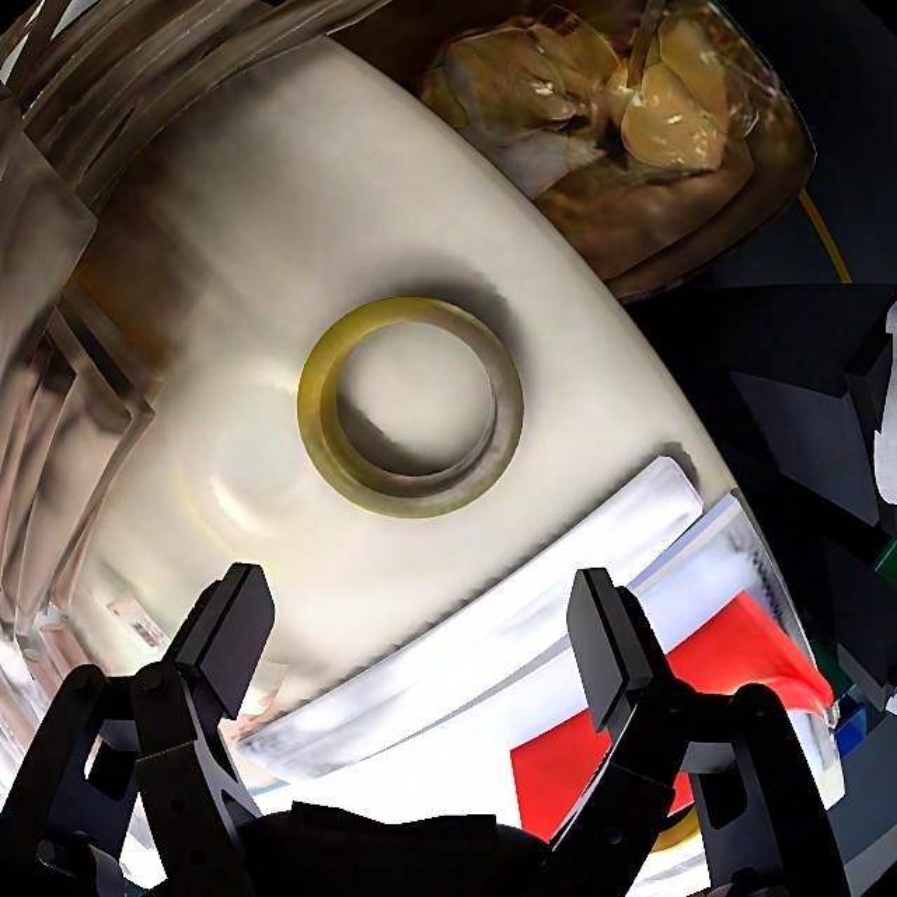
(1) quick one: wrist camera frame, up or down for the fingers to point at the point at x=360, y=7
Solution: up
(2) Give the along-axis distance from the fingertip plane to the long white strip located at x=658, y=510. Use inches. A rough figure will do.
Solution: 3
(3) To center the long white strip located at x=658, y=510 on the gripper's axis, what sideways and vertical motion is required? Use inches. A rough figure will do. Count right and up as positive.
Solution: [4, -1]
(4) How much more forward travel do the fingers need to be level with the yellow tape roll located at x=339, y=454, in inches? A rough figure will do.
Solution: 3
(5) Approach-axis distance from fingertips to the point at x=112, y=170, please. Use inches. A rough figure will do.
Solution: 3
